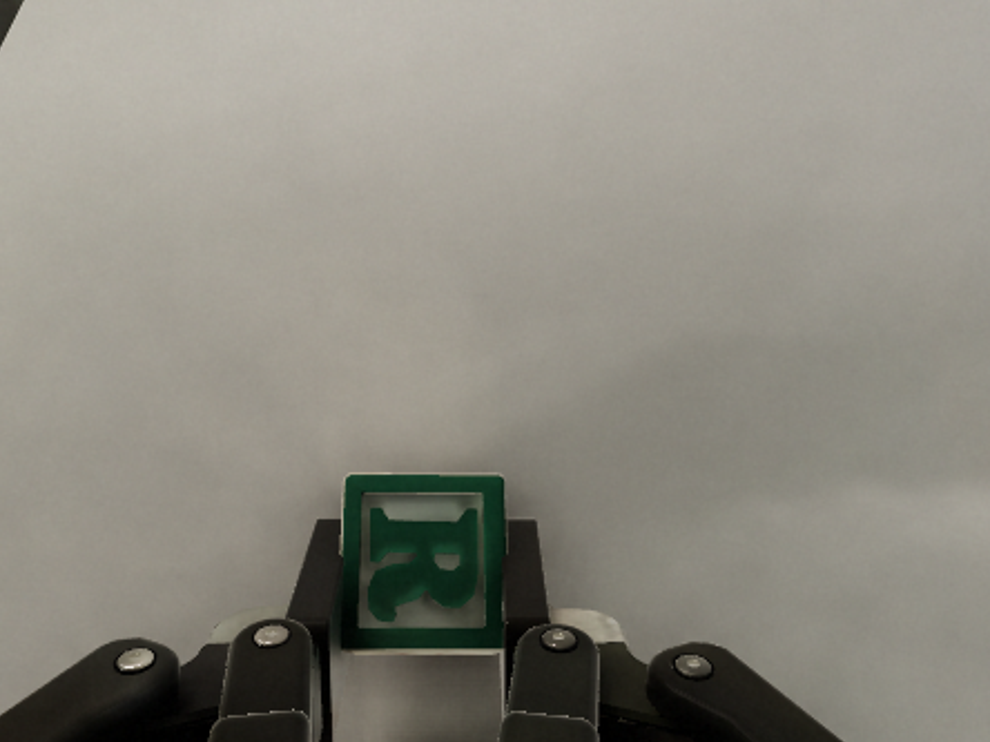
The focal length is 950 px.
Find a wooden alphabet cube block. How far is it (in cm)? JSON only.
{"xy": [431, 535], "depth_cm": 16.8}
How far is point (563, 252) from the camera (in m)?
0.232
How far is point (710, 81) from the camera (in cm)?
25.2
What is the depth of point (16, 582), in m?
0.201
